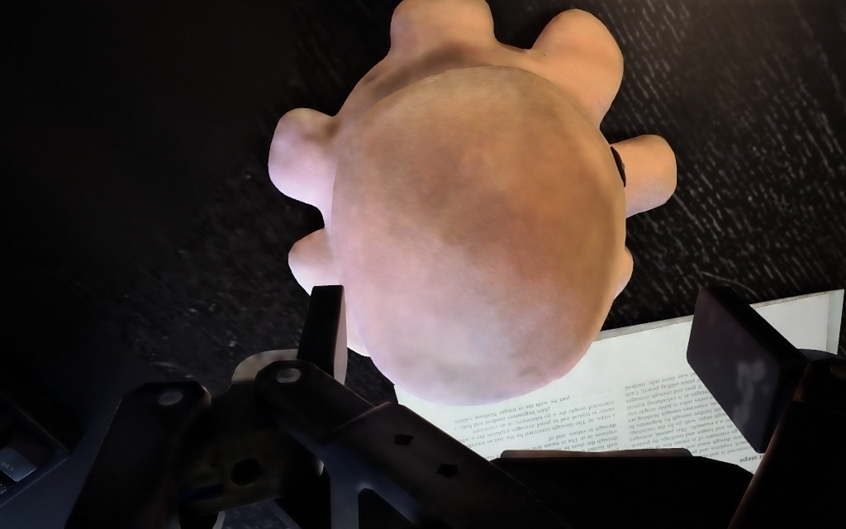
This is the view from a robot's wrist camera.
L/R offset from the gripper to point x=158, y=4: Left: 122 millimeters.
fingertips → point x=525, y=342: 32 millimeters.
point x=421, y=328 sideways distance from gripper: Left: 22 millimeters.
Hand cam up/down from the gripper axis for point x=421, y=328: Down.
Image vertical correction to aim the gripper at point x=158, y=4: Up.
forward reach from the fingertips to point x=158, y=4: 127 millimeters.
